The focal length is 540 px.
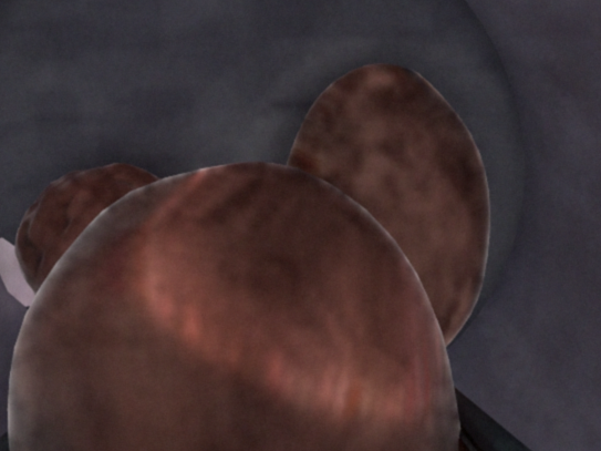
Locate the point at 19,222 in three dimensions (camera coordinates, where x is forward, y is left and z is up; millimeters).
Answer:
(199, 104, 1)

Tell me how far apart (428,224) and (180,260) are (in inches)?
4.94

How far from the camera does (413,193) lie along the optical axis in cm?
16.7

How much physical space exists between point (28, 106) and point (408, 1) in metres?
0.134

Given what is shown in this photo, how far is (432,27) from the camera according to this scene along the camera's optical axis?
0.186 metres

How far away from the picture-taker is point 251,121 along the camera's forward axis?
19.3 cm

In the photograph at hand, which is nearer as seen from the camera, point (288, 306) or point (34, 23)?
point (288, 306)

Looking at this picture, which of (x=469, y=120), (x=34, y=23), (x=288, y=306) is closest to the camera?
(x=288, y=306)

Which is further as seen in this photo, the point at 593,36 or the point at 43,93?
the point at 43,93

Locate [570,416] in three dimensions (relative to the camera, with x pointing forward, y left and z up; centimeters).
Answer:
(17.3, -8.6, -6.1)

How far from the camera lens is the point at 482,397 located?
0.208m

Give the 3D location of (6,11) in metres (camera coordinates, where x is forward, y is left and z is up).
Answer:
(0.173, 0.095, 0.069)

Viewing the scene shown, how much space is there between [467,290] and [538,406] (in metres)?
0.049

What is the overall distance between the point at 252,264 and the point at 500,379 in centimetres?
17.8

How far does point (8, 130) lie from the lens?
7.33 inches

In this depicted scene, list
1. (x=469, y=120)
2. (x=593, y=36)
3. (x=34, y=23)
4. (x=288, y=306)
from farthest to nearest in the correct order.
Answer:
(x=469, y=120) > (x=34, y=23) > (x=593, y=36) > (x=288, y=306)

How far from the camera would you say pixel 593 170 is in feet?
0.548

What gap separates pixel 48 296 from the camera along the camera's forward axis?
0.195 ft

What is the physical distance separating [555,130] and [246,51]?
0.348ft

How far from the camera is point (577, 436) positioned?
169mm

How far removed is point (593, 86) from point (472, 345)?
0.381 feet

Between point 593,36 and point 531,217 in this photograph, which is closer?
point 593,36

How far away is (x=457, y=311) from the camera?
178 mm
